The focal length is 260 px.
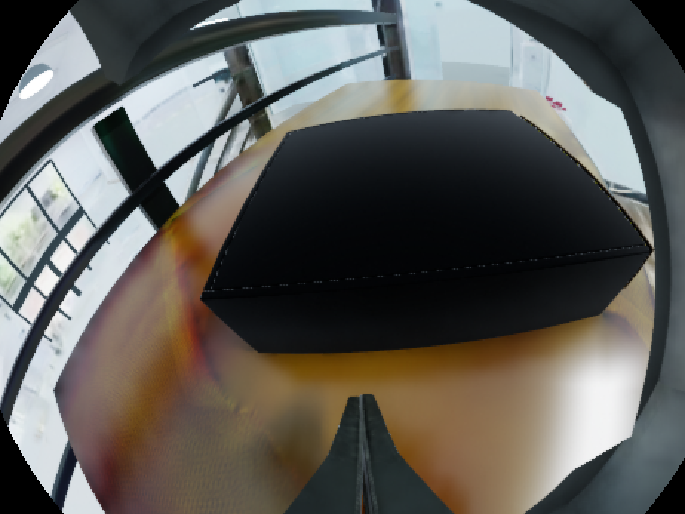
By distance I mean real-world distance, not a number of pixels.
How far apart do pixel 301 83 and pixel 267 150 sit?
0.416 metres

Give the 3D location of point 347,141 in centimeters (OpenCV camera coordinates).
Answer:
(0.4, -9.5, 20.3)

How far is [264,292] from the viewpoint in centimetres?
11.1

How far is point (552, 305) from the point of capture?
0.108 m

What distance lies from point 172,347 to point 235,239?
0.126 meters

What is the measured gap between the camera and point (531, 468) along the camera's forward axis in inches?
3.09

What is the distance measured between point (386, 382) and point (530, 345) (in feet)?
0.301

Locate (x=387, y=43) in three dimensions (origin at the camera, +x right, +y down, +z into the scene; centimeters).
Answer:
(26.9, -136.9, 128.3)

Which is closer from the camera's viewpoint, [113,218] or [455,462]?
[455,462]

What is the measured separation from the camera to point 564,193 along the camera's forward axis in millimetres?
113

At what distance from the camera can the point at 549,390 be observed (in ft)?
0.340

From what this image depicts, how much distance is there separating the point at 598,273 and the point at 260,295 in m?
0.165

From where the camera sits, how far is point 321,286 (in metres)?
0.106

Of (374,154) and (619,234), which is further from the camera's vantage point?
(374,154)

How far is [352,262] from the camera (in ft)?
0.366

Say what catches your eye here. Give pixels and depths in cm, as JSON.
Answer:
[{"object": "black box", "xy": [466, 255], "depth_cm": 10.1}]

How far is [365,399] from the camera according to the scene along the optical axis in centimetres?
8.4

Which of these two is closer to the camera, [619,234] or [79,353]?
[619,234]
